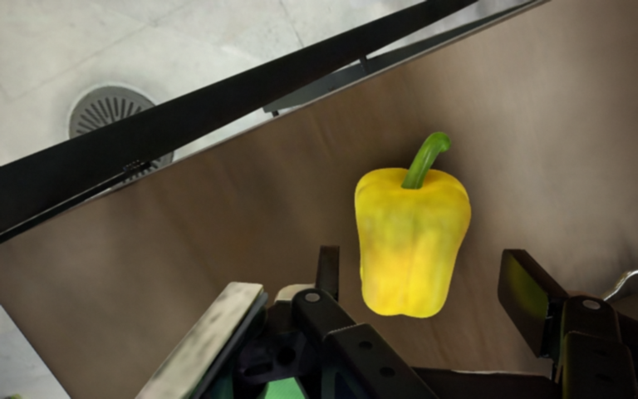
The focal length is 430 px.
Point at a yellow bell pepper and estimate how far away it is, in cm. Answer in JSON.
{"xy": [402, 214], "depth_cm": 15.5}
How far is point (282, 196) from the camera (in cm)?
19.9
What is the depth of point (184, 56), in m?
0.868
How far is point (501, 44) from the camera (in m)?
0.173
